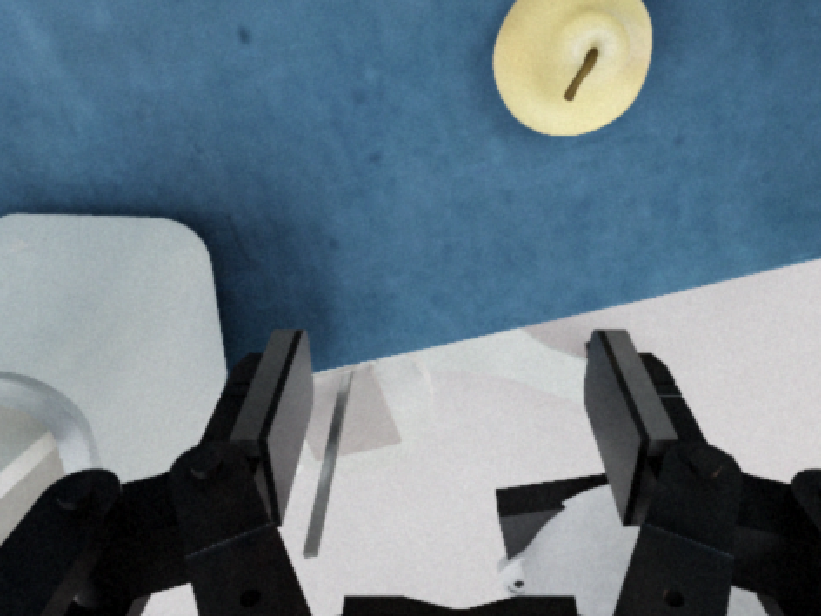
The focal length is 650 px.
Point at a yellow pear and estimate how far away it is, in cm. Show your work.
Position in the image: (545, 72)
Endpoints: (493, 51), (650, 51)
Span in pixels = 650 - 493 = 157 px
Real span: about 6.7 cm
Depth = focal length * real span / span in pixels = 650 * 6.7 / 157 = 27.7 cm
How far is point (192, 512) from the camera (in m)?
0.097
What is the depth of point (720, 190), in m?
0.365
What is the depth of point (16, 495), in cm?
35.3
